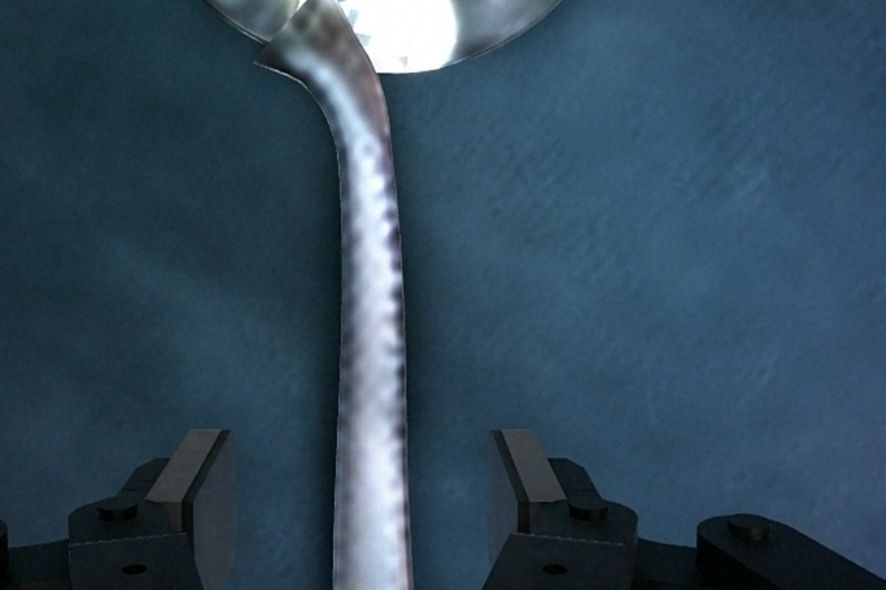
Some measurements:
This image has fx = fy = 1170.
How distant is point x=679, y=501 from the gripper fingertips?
Approx. 2.7 in
